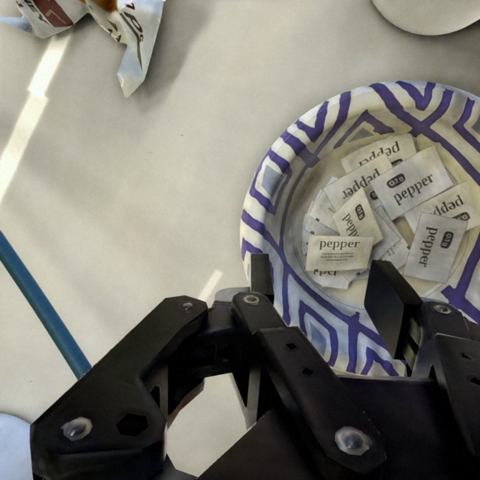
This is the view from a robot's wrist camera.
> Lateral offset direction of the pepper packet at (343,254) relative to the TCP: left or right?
right
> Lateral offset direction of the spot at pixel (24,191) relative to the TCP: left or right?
left
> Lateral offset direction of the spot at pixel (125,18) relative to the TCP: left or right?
left
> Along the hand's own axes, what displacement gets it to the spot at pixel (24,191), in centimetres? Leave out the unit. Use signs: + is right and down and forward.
[-16.2, -1.4, 9.0]
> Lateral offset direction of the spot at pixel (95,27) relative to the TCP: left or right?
left
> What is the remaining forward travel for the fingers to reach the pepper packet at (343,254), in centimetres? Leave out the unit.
5.9
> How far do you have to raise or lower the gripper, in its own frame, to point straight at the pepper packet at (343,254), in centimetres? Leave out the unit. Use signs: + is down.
1.3
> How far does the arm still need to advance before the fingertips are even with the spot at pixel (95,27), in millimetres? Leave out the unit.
99
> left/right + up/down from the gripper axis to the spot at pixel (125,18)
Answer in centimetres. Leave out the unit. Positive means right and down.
[-8.8, -10.6]
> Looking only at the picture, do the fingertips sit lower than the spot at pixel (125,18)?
yes
